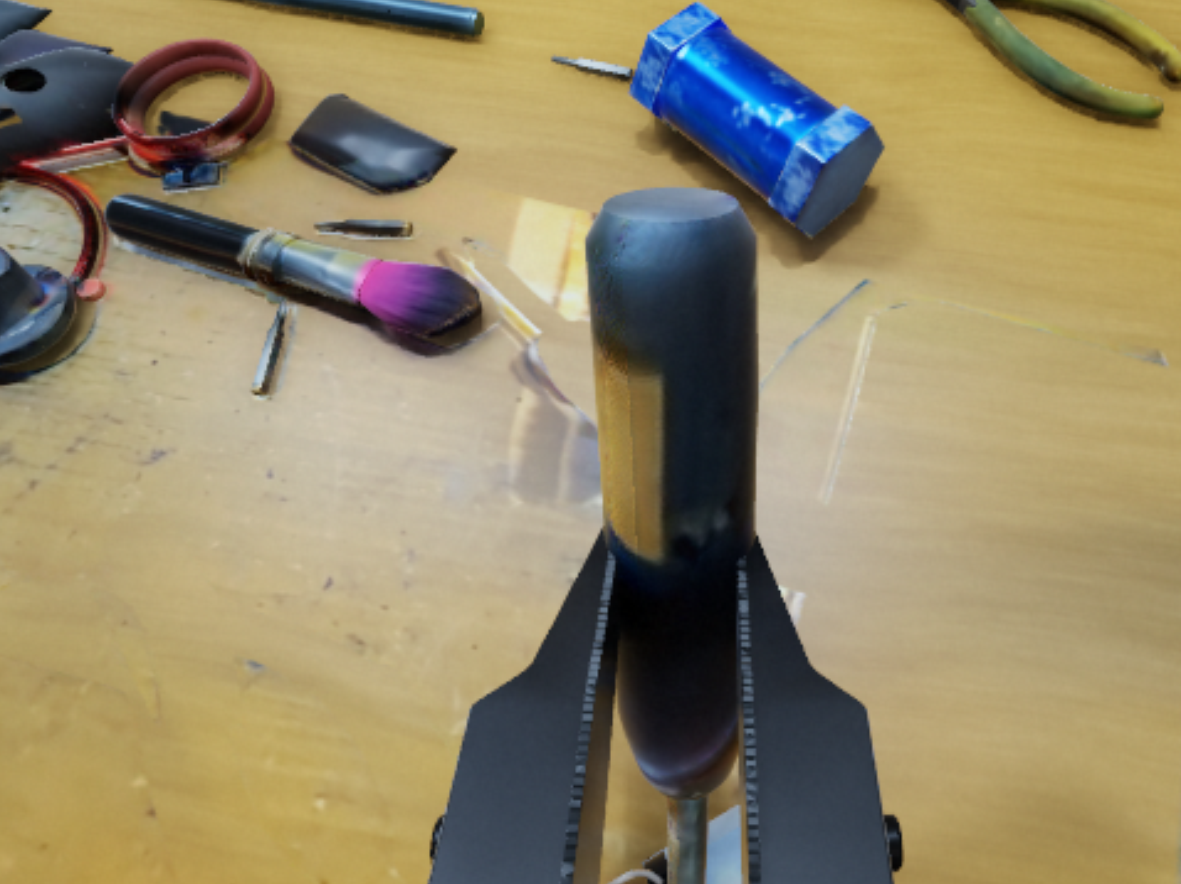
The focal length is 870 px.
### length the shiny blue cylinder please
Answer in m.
0.075 meters.

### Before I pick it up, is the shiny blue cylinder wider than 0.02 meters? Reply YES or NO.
YES.

